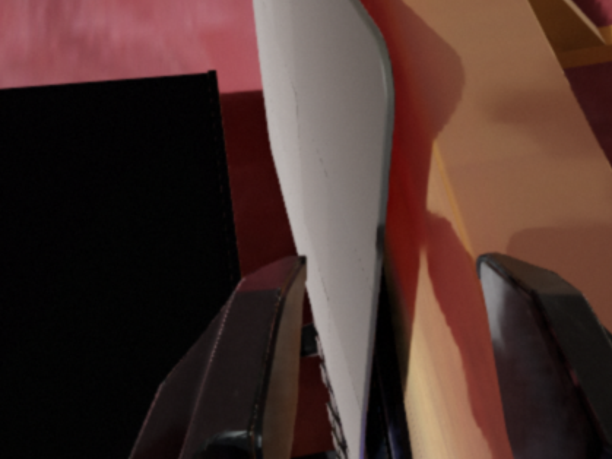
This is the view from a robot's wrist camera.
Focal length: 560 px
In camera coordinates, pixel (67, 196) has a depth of 56.4 centimeters.
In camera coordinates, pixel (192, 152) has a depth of 59.1 centimeters.
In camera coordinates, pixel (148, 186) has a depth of 57.4 centimeters.
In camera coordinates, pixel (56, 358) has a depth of 50.2 centimeters.
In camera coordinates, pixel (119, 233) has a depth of 55.4 centimeters.
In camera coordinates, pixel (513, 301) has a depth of 8.1 centimeters.
